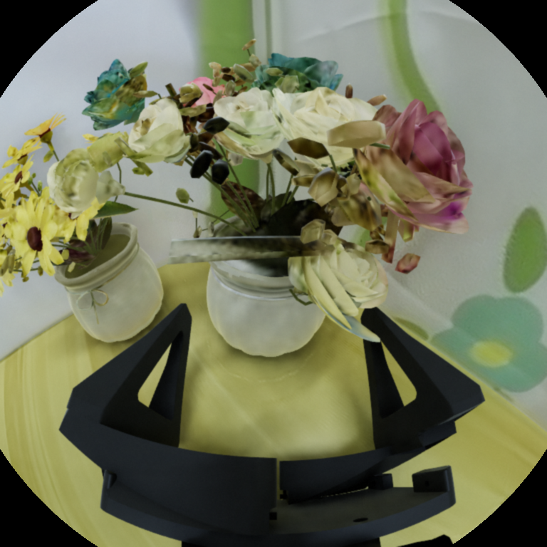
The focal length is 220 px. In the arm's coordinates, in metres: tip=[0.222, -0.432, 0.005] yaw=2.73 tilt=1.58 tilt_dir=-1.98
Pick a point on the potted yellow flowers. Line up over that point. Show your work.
Potted yellow flowers: at (105, 310)
Where the gripper would land: (276, 327)
Error right in the picture ≈ -0.126 m
Error up in the picture ≈ 0.005 m
Picture right, in the arm's axes = (cos(yaw), sin(yaw)) = (cos(2.73), sin(2.73)) = (-0.916, 0.400)
Picture up, in the arm's axes = (-sin(yaw), cos(yaw)) = (-0.400, -0.916)
Move = error right * picture right + error up * picture up = -0.126 * (-0.916, 0.400) + 0.005 * (-0.400, -0.916) = (0.113, -0.055) m
Target = tip + move = (0.222, -0.432) + (0.113, -0.055) = (0.335, -0.487) m
Distance to move = sqrt(0.113^2 + (-0.055)^2) = 0.126 m
Lined up to begin with (within 0.02 m)? 0.126 >= 0.02, so no
